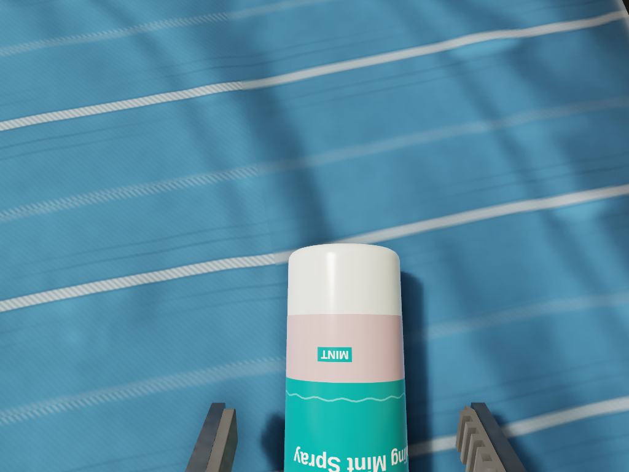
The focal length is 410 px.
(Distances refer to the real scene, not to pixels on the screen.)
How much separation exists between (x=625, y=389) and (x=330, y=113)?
0.137m

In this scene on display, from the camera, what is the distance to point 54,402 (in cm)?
13.5

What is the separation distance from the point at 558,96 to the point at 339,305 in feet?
0.405

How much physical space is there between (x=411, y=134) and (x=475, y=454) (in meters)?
0.106

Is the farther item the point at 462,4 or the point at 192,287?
the point at 462,4

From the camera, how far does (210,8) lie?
169mm

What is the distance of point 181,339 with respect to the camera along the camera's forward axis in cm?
13.9

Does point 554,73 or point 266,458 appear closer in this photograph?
point 266,458

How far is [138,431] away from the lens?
0.133m

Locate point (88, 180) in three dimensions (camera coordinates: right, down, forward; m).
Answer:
(-0.083, -0.020, 0.153)

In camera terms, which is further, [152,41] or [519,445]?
[152,41]

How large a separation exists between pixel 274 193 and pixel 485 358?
0.091m

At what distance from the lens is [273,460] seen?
13.0 cm

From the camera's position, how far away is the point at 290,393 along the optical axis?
112 mm

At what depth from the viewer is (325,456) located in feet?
0.331

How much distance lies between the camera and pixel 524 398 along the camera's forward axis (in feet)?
0.438

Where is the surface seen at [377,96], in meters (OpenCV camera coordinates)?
(0.024, -0.054, 0.159)
